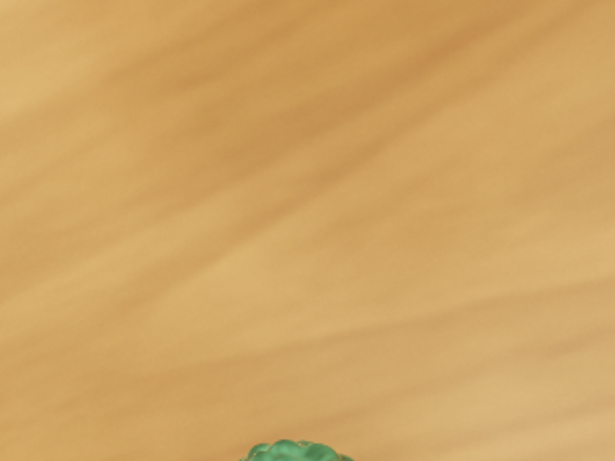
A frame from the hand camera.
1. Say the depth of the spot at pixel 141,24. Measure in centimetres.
15.5
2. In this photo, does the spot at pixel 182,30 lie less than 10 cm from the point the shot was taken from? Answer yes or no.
No.
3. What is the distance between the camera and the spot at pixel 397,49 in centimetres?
14.9
